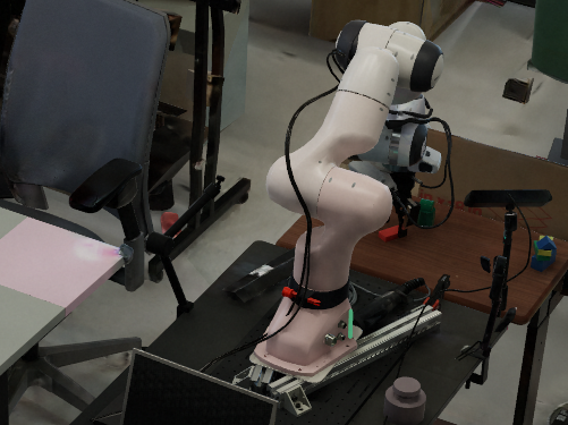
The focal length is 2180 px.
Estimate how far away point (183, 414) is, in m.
4.083
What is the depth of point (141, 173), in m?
5.179
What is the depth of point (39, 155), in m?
5.423
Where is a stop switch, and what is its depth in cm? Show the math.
Location: (403, 391)
Endpoints: (384, 399), (424, 403)
Size in the image = √((424 - 384)² + (403 - 399)²) = 40 px
Physical size ≈ 7.9 cm
Distance from the camera = focal length · physical size / size in the image = 2180 · 7.9 / 40 = 430.6 cm
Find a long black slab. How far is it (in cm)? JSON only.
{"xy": [272, 269], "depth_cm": 469.8}
